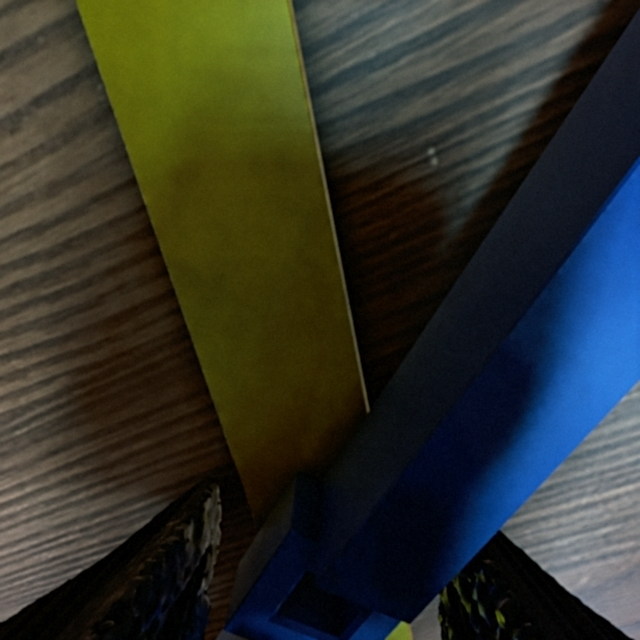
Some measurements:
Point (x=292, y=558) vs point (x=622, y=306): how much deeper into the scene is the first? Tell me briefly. About 1.0 in.
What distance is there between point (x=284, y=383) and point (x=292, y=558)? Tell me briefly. Just about 1.1 in.
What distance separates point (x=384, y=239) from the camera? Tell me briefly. About 2.9 in from the camera.
